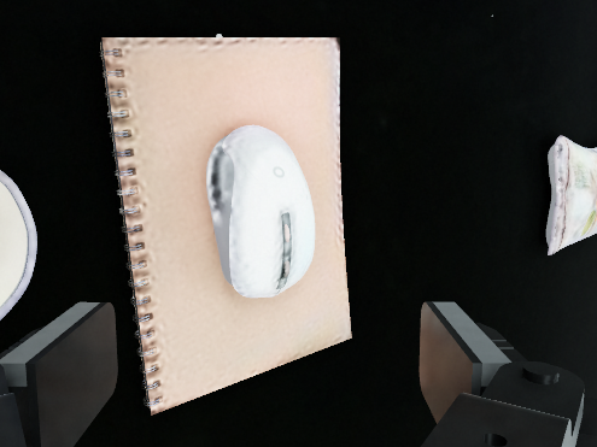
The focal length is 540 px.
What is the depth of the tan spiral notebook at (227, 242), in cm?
32.4
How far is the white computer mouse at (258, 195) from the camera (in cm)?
31.4
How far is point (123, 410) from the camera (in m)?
0.308
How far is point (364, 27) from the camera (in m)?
0.376
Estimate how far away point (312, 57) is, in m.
0.344
